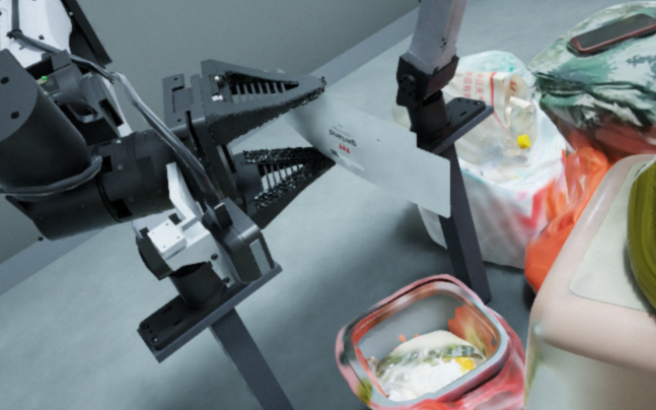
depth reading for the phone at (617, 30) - 47 inches
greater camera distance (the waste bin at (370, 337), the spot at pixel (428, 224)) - The spot at pixel (428, 224)
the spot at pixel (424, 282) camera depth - 37 inches
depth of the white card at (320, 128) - 16 inches
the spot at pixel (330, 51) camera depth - 93 inches
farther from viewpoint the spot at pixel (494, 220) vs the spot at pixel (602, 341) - The spot at pixel (494, 220)
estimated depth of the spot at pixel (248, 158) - 17 inches
